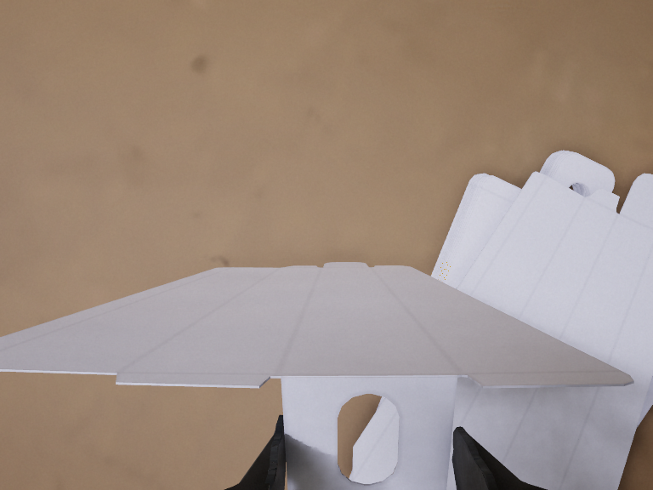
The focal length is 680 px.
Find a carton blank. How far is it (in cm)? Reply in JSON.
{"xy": [229, 335], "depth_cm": 16.6}
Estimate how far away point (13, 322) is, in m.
0.371
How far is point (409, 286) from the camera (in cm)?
25.5
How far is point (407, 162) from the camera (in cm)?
38.3
